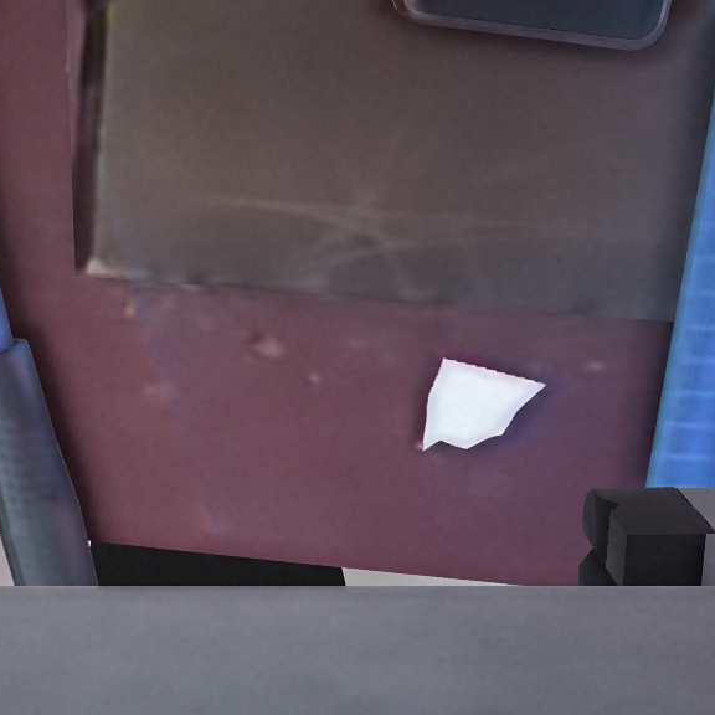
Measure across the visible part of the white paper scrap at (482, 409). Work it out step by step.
True span ≈ 2.3 cm
Endpoints: (473, 445), (492, 370)
Apparent span = √((492 - 473)² + (445 - 370)²) = 77 px
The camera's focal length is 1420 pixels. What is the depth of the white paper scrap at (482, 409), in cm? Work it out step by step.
Depth = focal length × true span / apparent span = 1420 × 2.3 / 77 = 42.4 cm
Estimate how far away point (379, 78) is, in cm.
39.0
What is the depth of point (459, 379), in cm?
41.2
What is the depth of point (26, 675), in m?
0.099
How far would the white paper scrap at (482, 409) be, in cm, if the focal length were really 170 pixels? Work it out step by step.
Depth = focal length × true span / apparent span = 170 × 2.3 / 77 = 5.1 cm
